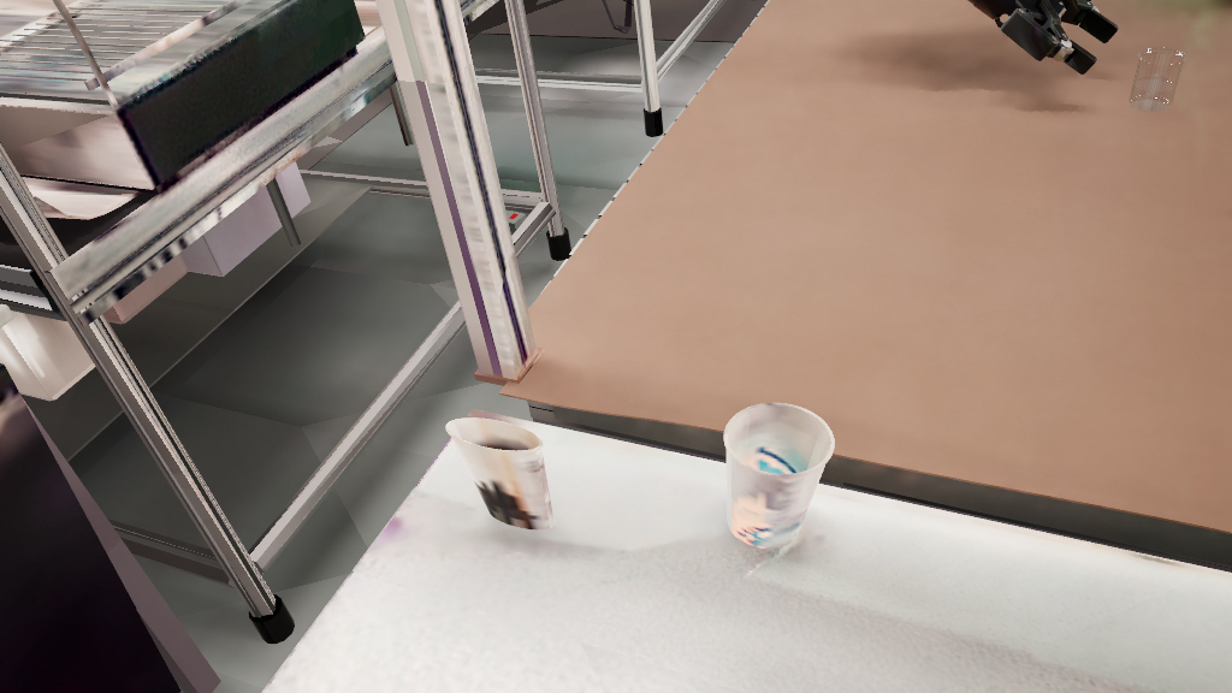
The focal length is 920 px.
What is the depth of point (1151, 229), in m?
0.87
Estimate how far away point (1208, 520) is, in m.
0.61
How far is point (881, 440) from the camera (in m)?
0.70
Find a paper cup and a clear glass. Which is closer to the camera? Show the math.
Paper cup: pixel (758, 442), depth ≈ 66.1 cm
Clear glass: pixel (1153, 80), depth ≈ 101.1 cm
Comparison: 66.1 < 101.1
Closer: paper cup
